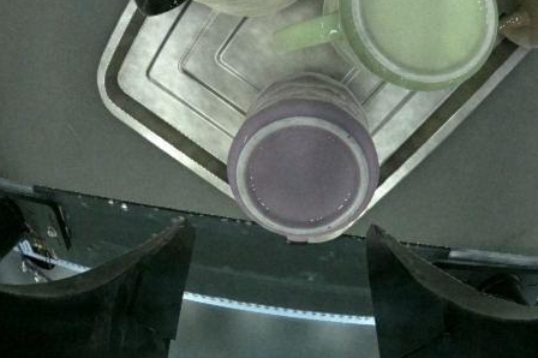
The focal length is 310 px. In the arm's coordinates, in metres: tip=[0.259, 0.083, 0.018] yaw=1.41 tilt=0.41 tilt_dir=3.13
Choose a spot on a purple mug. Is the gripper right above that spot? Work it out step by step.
Purple mug: pixel (324, 143)
Where the gripper would land: (286, 181)
Error right in the picture ~ 0.019 m
Error up in the picture ~ 0.023 m
Picture right, in the arm's axes = (cos(yaw), sin(yaw)) = (cos(1.41), sin(1.41)) = (0.160, 0.987)
Picture up, in the arm's axes = (-sin(yaw), cos(yaw)) = (-0.987, 0.160)
Move = error right * picture right + error up * picture up = 0.019 * (0.160, 0.987) + 0.023 * (-0.987, 0.160) = (-0.020, 0.022) m
Goal = tip + move = (0.259, 0.083) + (-0.020, 0.022) = (0.239, 0.105) m
Distance to move = sqrt((-0.020)**2 + 0.022**2) = 0.030 m
Lined up (within 0.02 m)? 0.030 >= 0.02, so no
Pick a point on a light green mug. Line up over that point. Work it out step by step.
Light green mug: pixel (383, 1)
Where the gripper would land: (286, 181)
Error right in the picture ~ 0.038 m
Error up in the picture ~ 0.095 m
Picture right, in the arm's axes = (cos(yaw), sin(yaw)) = (cos(1.41), sin(1.41)) = (0.160, 0.987)
Picture up, in the arm's axes = (-sin(yaw), cos(yaw)) = (-0.987, 0.160)
Move = error right * picture right + error up * picture up = 0.038 * (0.160, 0.987) + 0.095 * (-0.987, 0.160) = (-0.088, 0.053) m
Goal = tip + move = (0.259, 0.083) + (-0.088, 0.053) = (0.171, 0.136) m
Distance to move = sqrt((-0.088)**2 + 0.053**2) = 0.103 m
Lined up already (within 0.02 m)? 0.103 >= 0.02, so no
